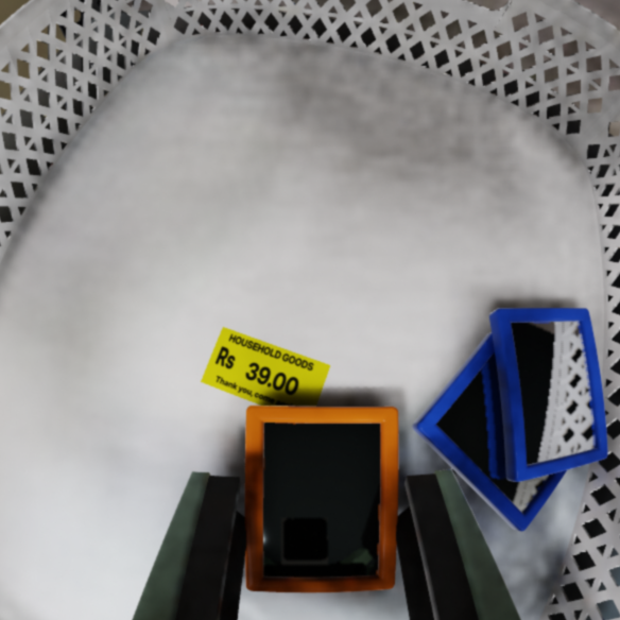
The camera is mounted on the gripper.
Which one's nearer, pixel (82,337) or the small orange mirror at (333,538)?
small orange mirror at (333,538)
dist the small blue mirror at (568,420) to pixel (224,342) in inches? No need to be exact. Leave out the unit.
4
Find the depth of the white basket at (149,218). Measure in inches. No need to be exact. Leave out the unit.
5
